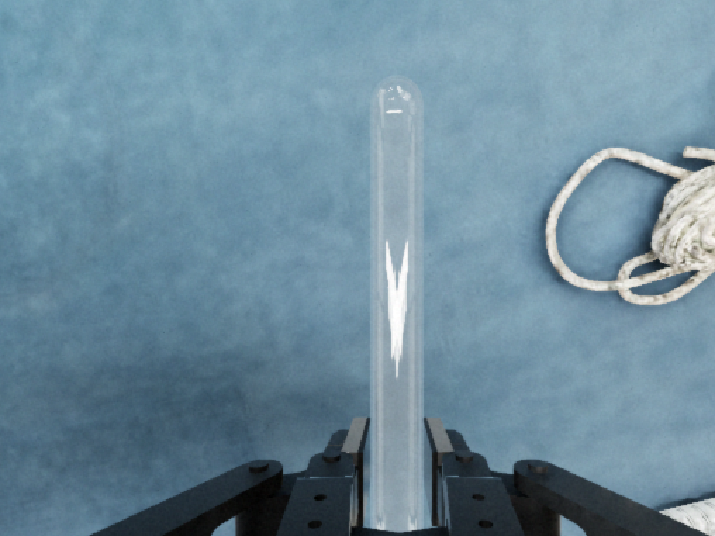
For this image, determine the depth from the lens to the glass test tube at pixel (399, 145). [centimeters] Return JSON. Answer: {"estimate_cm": 13.7}
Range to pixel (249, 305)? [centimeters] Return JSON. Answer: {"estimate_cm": 22.6}
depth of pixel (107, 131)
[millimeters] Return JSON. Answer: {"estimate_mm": 232}
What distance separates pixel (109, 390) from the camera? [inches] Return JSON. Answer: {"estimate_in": 9.2}
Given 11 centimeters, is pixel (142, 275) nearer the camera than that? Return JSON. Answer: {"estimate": false}
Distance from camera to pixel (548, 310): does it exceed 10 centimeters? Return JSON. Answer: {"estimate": true}
